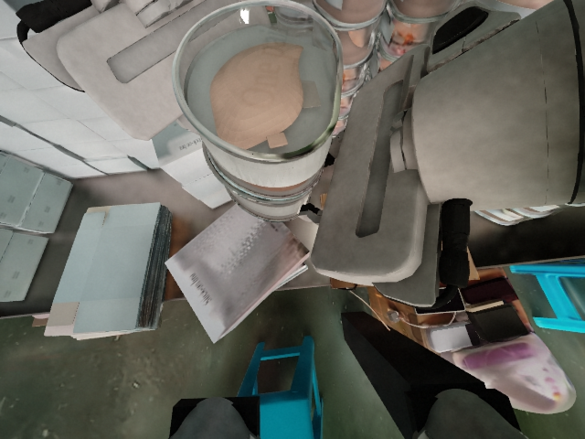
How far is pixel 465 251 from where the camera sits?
0.280 feet

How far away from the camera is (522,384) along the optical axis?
461 mm

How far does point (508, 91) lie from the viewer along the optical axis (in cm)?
6.5

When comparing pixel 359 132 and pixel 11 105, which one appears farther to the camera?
pixel 11 105

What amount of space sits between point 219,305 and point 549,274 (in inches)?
62.84

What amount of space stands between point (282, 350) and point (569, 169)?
1.104 m

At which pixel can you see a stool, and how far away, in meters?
[287,405], 0.572 meters

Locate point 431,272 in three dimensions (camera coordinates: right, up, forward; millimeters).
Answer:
(72, -27, 89)

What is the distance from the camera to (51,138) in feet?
1.404

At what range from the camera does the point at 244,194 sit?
0.163 meters

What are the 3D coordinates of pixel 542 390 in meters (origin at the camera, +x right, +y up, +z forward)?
(0.654, -0.449, 0.450)

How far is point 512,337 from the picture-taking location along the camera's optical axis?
571 millimetres

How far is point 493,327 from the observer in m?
0.554

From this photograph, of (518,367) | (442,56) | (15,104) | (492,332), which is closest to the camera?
(442,56)

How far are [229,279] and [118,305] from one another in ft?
1.102

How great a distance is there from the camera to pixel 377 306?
0.952 meters

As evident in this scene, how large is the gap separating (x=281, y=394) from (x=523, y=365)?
0.721 metres

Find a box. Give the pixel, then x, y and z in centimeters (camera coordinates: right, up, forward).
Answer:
[230, 268], at (-8.9, -7.0, 24.7)

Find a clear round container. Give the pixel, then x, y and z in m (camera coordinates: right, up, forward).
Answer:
[287, 207], at (-0.005, 0.013, 0.179)
